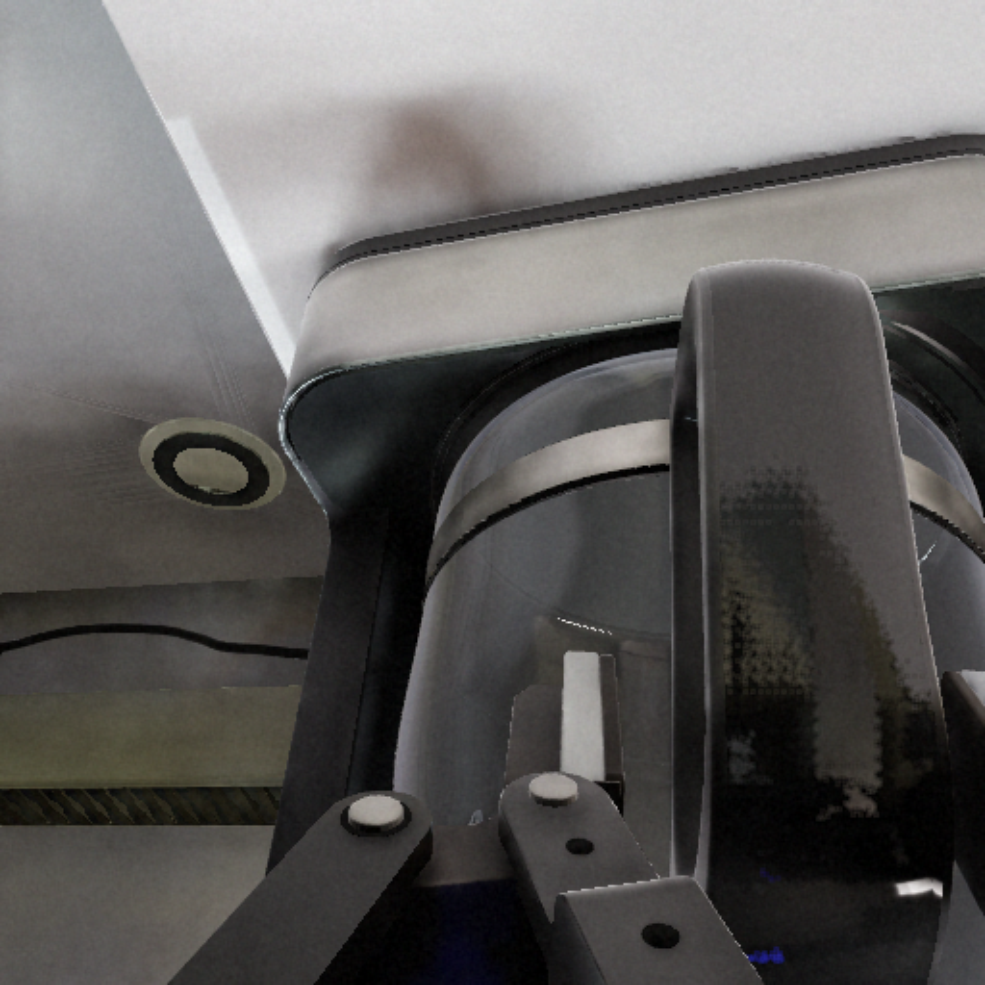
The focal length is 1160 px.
How far left or right of the fingertips is point <770, 47>? I need it in centimetres.
Right by 1.2cm.
To center the gripper's aim on point <649, 118>, which vertical direction in the camera picture?
Up.
Based on this wrist cam shot, is point <333, 543> left of where the TCP is now? Return a boolean.
True
Exercise: find the lateral displacement from the fingertips to point <649, 118>. I need it in centimetres.
Left by 1.4cm.
31cm forward along the gripper axis — would that still leave it short of point <333, 543>? Return a boolean.
False
My hand camera: how far up or down to point <770, 47> from my aim? I need it in centimetres.
Up by 10.2cm.
